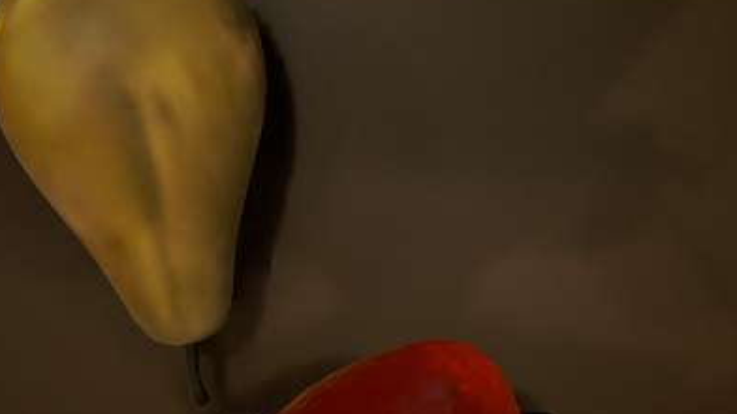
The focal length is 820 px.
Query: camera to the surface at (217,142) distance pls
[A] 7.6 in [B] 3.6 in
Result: [A]
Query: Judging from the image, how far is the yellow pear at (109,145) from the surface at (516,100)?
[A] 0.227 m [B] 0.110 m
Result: [B]
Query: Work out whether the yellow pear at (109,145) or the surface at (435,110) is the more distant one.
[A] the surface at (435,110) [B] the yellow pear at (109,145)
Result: [A]
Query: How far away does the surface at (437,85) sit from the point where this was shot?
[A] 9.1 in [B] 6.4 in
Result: [A]
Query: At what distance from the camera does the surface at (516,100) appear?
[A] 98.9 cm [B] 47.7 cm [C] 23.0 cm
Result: [C]
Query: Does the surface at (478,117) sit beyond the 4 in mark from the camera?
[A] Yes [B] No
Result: [A]
